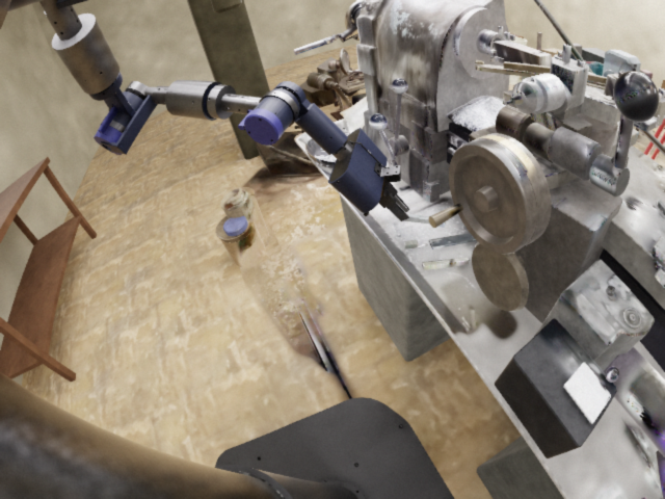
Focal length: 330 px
Depth check: which is nearer the camera, the metal machine component seen at (x=350, y=31) or the point at (x=544, y=313)? Format: JSON
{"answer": "point at (x=544, y=313)"}
distance camera the point at (x=77, y=445)
Measure in centimetres. Format: JSON
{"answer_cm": 8.9}
Say which is nearer to the lens: the point at (x=616, y=256) or the point at (x=399, y=284). Format: JSON
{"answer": "point at (x=616, y=256)"}
Work out which of the point at (x=462, y=239) and the point at (x=349, y=14) is closer to the camera. Format: JSON
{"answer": "point at (x=462, y=239)"}
